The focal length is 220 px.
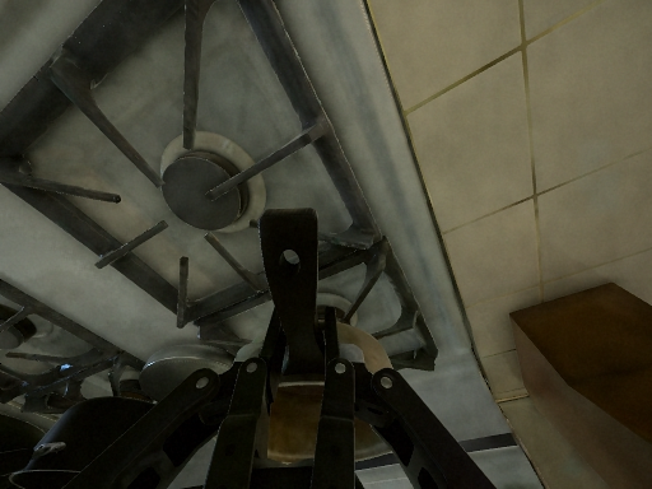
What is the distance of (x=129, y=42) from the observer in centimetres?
14.4

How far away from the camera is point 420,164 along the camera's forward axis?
179 millimetres

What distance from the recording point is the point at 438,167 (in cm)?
18.0

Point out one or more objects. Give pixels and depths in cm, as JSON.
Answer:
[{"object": "burner grate", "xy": [42, 97], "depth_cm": 15.4}]

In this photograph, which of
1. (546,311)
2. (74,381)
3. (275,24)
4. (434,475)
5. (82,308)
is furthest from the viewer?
(74,381)

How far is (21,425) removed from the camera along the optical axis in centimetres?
42.5

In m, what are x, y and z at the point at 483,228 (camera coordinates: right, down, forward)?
(0.146, -0.015, 0.207)

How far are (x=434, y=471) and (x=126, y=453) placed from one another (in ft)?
0.312

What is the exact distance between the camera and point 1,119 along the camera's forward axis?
16.1cm

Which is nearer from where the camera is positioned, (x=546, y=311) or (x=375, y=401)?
(x=375, y=401)

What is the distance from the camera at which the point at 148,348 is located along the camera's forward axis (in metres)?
0.326

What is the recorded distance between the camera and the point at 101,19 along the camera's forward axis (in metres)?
0.133

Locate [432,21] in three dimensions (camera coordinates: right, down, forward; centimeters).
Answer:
(6.5, -13.6, 13.6)

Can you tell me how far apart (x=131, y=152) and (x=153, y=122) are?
6.1 cm

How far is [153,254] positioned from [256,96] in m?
0.206

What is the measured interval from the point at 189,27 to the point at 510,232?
11.09 inches

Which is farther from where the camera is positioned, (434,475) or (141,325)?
(141,325)

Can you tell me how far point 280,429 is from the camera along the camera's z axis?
9.08 inches
